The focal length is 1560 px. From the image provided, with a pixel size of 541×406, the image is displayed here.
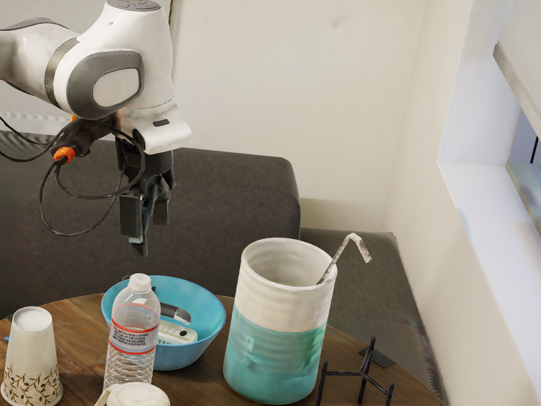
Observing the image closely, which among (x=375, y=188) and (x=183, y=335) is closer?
(x=183, y=335)

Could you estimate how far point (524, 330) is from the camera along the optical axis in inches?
109.22

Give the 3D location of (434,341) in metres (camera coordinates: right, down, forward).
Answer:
(0.340, 0.288, 3.237)

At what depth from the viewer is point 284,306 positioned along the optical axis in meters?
2.05

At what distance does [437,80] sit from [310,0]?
0.35 m

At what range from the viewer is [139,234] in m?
2.03

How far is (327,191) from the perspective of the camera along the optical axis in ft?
12.21

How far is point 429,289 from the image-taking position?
3.30 meters

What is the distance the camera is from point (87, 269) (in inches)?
128.29

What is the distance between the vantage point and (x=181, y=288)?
2.26m

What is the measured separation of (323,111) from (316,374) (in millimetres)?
1522

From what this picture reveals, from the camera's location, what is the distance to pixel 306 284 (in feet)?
7.12

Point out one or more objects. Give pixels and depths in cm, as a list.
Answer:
- black wire stand [368,359]: 210.0 cm
- metal utensil [360,245]: 200.5 cm
- white patterned paper cup [26,387]: 203.7 cm
- clear water bottle [130,327]: 200.0 cm

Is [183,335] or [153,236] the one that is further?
[153,236]

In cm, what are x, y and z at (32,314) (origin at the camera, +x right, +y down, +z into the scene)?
(-31.3, 14.7, 204.9)

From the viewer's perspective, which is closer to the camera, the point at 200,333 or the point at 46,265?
the point at 200,333

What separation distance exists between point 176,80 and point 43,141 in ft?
1.21

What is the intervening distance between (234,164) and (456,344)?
2.140ft
